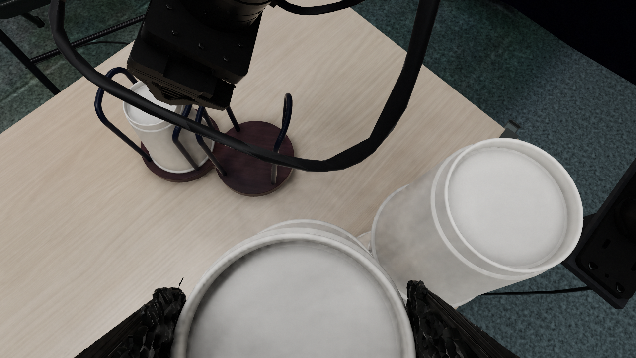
Which lies at the greater depth: the spot at pixel (169, 281) or the spot at pixel (119, 76)?

The spot at pixel (119, 76)

Which lies at the greater depth: the spot at pixel (584, 139) or the cup holder @ (246, 177)?

The spot at pixel (584, 139)

Which lies at the greater depth: the spot at pixel (576, 335) or the spot at pixel (273, 17)?

The spot at pixel (576, 335)

Guess how far the spot at pixel (591, 198) is from the lens. In m, please. Round it.

1.19m

How far is the spot at pixel (479, 69) from where the picture was taken, in m? Round it.

1.34m

How far is the spot at pixel (273, 17) located from the cup holder @ (246, 177), in m? Round it.

0.28m

how far the spot at pixel (591, 198) from the spot at pixel (169, 281)
In m, please. Round it.

1.31m

